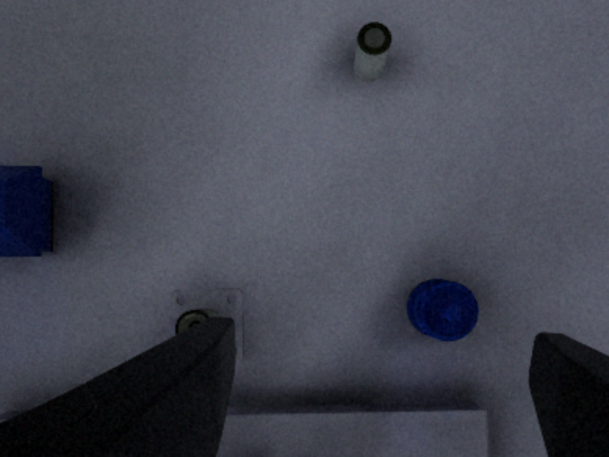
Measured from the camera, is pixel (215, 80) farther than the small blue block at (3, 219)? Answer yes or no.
Yes.
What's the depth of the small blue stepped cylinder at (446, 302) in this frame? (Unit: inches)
5.4 inches.
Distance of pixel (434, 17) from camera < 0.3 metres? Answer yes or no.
Yes.
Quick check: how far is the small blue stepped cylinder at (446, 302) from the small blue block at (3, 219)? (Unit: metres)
0.097 metres.
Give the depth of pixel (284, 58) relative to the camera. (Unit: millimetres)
158 millimetres.
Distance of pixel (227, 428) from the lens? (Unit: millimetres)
141 millimetres.
